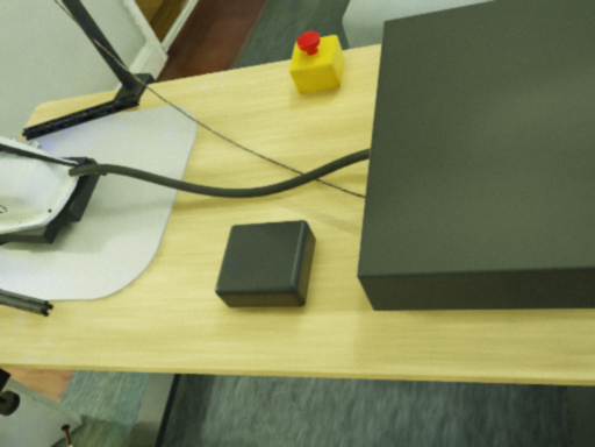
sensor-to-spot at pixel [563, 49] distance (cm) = 77.6
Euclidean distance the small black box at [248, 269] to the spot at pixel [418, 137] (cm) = 28.8
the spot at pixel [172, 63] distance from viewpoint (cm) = 265.3
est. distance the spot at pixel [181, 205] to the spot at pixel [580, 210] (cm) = 61.0
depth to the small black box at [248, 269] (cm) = 78.2
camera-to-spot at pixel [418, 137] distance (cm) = 76.9
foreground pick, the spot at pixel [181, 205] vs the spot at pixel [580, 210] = spot at pixel [580, 210]
